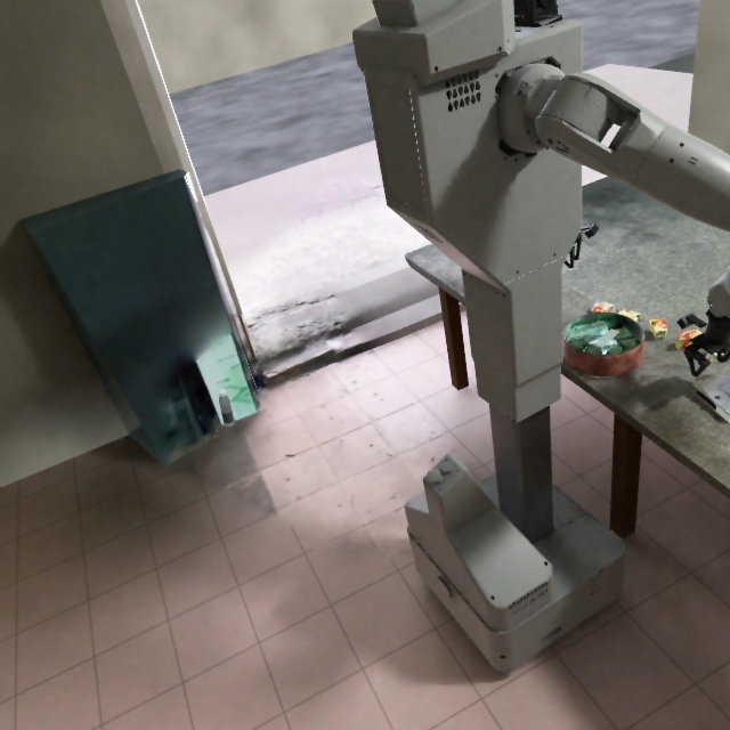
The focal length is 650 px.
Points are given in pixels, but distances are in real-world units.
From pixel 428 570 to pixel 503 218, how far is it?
1.212m

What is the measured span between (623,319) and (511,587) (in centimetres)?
85.5

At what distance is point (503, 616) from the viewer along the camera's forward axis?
1719 mm

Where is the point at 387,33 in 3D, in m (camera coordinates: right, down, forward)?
(0.039, -0.578, 1.131)

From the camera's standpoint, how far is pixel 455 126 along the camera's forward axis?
117.7 cm

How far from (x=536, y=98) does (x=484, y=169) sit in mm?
158

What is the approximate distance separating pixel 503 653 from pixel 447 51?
1.531m

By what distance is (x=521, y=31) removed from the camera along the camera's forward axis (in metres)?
1.222

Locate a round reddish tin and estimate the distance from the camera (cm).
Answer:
[595,361], 182.5 cm

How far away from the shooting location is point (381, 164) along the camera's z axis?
133.0 centimetres

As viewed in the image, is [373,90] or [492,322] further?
[492,322]

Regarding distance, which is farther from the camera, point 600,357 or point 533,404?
point 600,357

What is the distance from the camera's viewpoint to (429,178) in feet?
3.932

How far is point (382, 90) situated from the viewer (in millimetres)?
1206

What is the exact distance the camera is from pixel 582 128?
1.088 metres

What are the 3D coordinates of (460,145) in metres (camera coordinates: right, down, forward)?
(0.176, -0.406, 1.199)

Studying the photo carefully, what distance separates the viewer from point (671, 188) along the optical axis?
1076 mm
